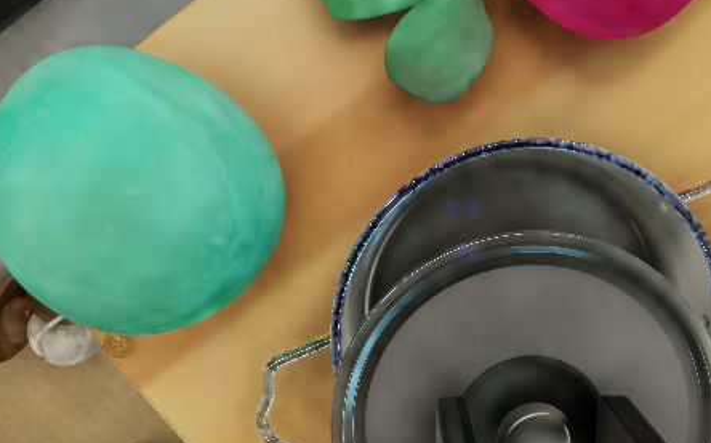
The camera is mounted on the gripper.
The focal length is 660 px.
| point column 441, row 400 depth estimate | 15.2 centimetres |
| point column 252, row 165 depth estimate | 14.8 centimetres |
| the green plush toy at pixel column 154, row 187 depth estimate | 13.5 centimetres |
| point column 649, row 232 depth estimate | 18.1 centimetres |
